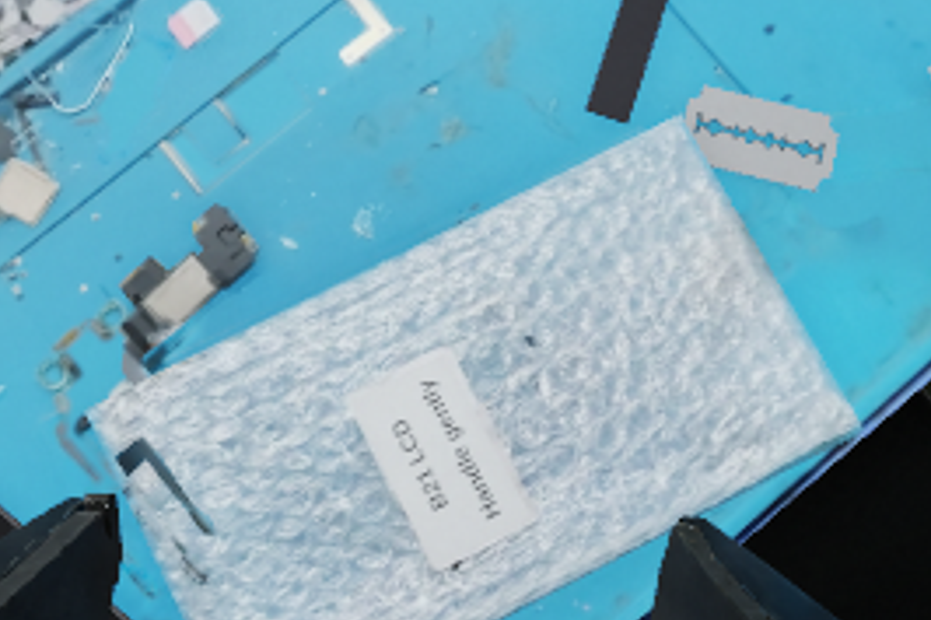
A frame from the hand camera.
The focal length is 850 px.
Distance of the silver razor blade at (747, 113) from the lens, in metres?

0.230 m

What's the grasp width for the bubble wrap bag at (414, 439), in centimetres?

9.4 cm

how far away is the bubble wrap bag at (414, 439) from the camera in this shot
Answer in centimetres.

21.7 cm

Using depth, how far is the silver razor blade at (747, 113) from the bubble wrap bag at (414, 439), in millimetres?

125 mm

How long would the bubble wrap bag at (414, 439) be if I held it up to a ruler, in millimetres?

174 mm

